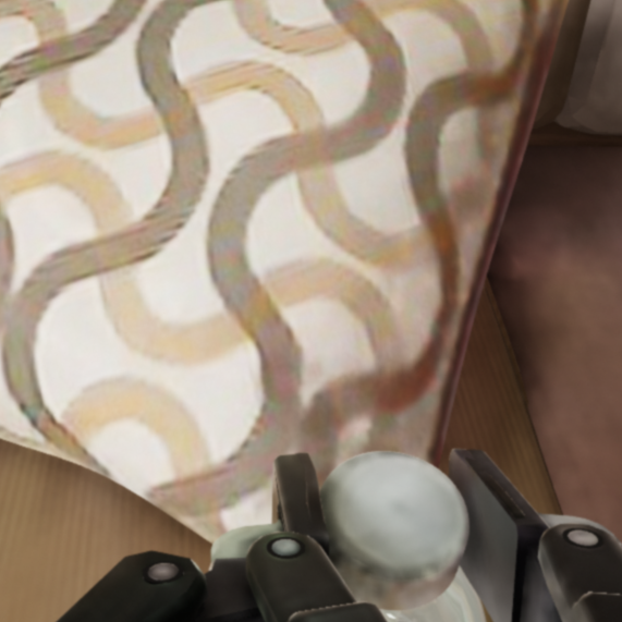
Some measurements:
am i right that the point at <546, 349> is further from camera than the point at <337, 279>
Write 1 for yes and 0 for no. 1
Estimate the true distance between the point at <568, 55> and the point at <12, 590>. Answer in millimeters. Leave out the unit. 697
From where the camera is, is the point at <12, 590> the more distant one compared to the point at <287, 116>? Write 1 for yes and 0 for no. 0
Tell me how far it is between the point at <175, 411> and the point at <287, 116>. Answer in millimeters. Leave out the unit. 200
